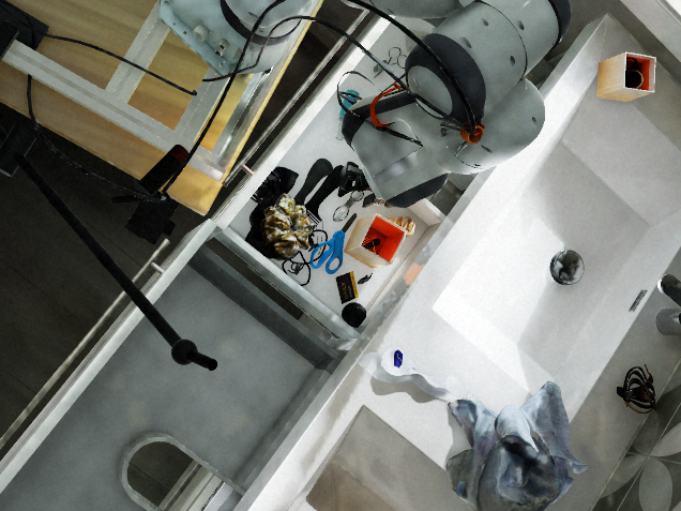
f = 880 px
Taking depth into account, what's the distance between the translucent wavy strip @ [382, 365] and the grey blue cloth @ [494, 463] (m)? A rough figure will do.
0.2 meters

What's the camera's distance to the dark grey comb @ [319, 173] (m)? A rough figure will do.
1.7 meters

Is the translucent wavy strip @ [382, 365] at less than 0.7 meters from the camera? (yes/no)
no

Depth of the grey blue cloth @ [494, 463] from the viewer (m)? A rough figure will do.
1.4 meters

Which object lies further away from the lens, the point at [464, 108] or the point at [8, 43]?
the point at [8, 43]

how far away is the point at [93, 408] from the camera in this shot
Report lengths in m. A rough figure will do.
1.5 meters

